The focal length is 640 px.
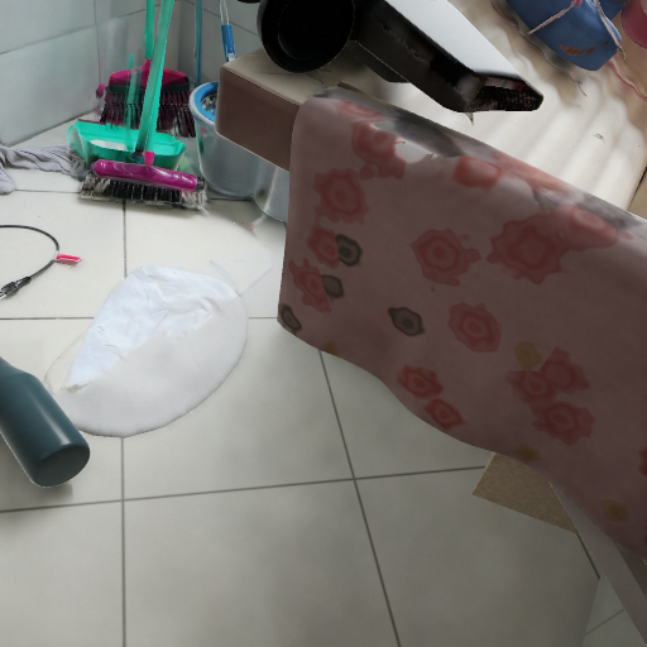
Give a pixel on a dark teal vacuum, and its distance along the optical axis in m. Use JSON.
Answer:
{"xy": [20, 429], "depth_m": 0.998}

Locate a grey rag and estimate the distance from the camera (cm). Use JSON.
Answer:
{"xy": [48, 157], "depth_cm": 162.2}

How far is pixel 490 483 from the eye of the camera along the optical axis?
51.6cm

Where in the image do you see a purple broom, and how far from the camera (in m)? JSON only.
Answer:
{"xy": [191, 190], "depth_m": 1.585}

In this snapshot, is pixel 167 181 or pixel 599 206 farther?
pixel 167 181

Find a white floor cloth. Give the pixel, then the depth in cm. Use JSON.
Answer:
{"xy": [149, 335], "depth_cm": 128.0}

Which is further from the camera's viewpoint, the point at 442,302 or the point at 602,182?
the point at 602,182

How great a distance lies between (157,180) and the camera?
1561 millimetres

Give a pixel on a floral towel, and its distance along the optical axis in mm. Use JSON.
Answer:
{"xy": [449, 303], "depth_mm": 382}

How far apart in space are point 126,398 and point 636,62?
958 mm

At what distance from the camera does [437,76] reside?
0.36 m

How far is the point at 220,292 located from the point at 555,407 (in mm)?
1121

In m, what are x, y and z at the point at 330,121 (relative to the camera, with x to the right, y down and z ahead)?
(0.004, -0.110, 0.347)

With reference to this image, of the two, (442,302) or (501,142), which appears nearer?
(442,302)

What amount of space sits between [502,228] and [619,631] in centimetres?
89.9

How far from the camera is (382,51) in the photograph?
38.6cm

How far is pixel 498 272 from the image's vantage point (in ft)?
1.14

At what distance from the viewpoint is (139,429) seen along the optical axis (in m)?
1.16

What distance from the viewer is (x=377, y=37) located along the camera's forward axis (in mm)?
386

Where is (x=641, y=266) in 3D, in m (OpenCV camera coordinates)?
(0.153, -0.028, 0.307)

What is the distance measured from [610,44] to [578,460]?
16.79 inches

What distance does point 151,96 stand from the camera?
1.47 m
